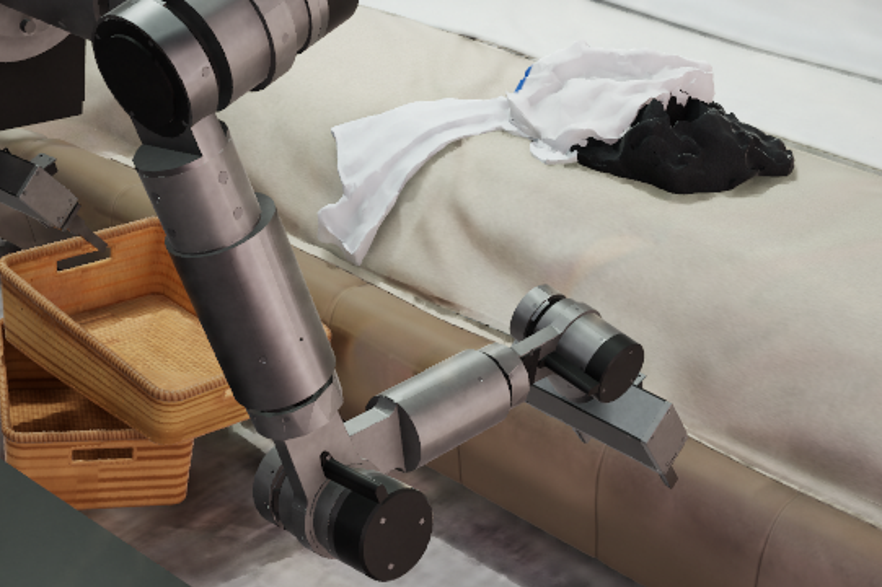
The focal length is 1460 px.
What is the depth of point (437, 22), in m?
2.452
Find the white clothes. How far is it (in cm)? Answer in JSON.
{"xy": [581, 79], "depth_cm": 204.1}
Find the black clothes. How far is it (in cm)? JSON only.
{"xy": [675, 134], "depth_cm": 195.0}
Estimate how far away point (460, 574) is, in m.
1.922
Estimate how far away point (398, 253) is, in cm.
205.6
